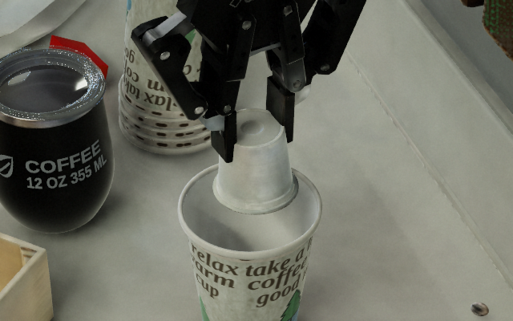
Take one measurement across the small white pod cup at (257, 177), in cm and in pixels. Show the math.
Actual size ≈ 6.0 cm
Endpoints: (250, 214), (271, 114)
Size in the image = √((271 - 250)² + (214 - 114)²) = 102 px
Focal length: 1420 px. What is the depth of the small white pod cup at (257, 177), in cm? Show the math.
Distance from the camera = focal length · actual size / size in the image = 1420 · 6.0 / 102 = 83.5 cm
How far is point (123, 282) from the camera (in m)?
0.989
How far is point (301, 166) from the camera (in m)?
1.085
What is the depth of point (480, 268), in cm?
100.1
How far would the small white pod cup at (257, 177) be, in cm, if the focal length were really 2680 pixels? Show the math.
Distance from the camera = focal length · actual size / size in the image = 2680 · 6.0 / 102 = 157.6 cm
